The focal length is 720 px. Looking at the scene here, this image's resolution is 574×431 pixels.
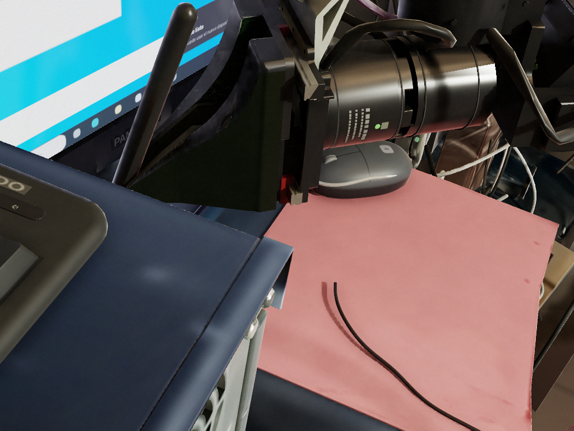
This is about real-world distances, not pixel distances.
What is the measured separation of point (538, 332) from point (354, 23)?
122.6 centimetres

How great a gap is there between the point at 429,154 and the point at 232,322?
608mm

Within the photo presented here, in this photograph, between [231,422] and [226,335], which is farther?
[231,422]

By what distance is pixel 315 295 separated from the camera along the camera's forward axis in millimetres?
533

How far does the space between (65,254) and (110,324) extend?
0.073 feet

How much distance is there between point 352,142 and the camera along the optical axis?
0.402 metres

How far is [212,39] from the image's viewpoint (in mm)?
583

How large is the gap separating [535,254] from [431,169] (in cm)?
19.7

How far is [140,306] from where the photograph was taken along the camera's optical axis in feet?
0.621

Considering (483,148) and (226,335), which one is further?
(483,148)

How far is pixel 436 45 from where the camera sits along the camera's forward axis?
381 mm

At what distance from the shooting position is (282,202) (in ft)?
1.362

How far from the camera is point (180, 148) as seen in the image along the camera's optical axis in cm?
38.7

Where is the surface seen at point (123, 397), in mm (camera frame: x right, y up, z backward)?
(-38, -43, -169)

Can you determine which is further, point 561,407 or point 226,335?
point 561,407

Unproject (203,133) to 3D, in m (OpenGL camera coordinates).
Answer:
(-0.044, 0.043, -0.380)

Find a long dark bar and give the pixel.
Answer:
(136, 142)

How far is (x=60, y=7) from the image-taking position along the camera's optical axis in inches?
16.92
